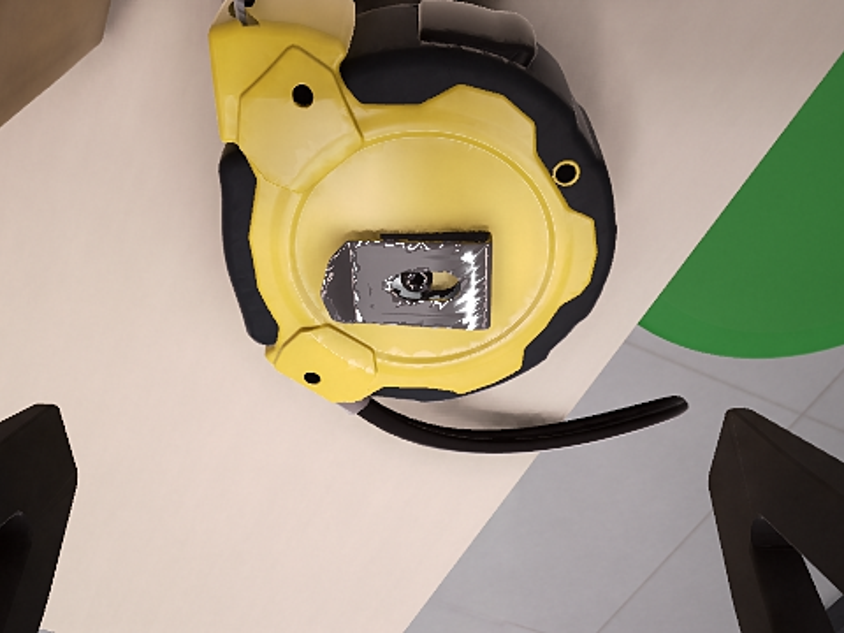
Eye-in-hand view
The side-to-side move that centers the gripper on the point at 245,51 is 29 millimeters left.
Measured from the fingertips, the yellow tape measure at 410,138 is 72 millimeters away.
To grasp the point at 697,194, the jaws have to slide right.
